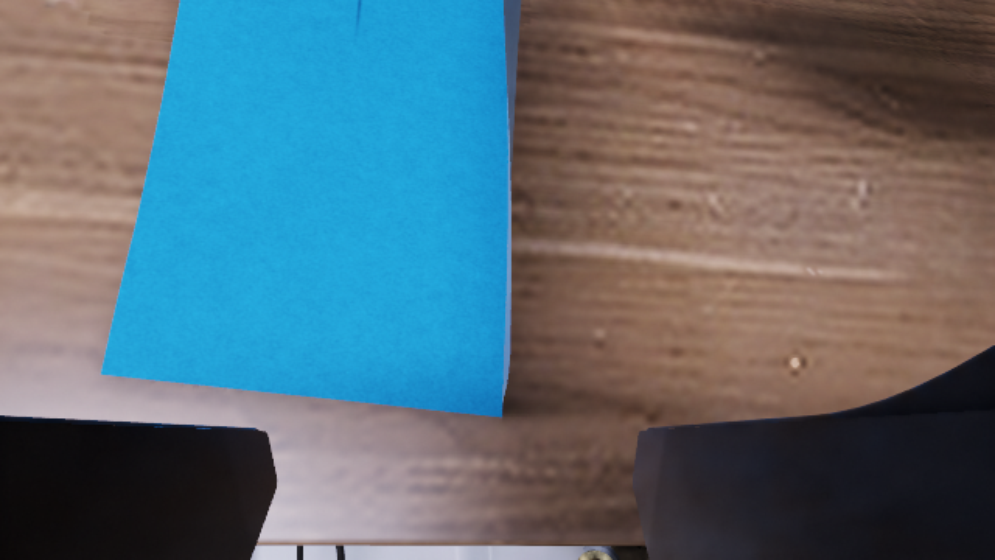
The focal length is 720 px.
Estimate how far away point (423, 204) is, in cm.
27.8
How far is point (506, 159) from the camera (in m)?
0.29
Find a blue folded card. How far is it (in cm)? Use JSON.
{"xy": [369, 241], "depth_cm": 27.0}
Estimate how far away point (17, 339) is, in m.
0.24
